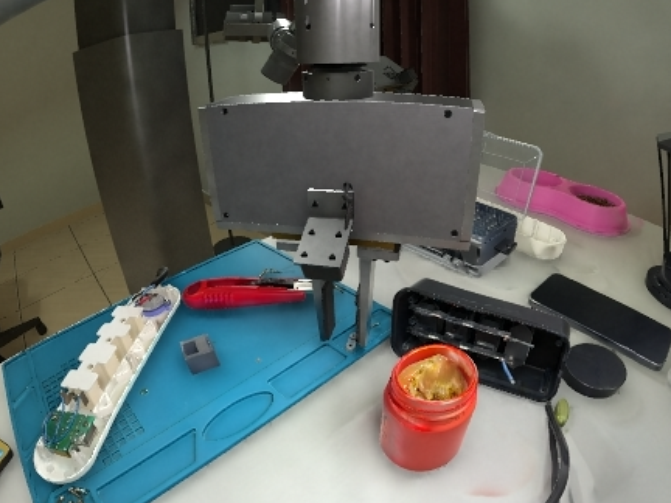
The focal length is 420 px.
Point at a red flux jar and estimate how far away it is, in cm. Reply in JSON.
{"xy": [431, 437], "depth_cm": 21.4}
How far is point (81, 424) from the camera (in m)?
0.23
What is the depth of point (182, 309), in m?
0.37
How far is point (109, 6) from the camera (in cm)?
44.0
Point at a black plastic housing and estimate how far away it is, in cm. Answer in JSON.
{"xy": [518, 350], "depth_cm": 29.3}
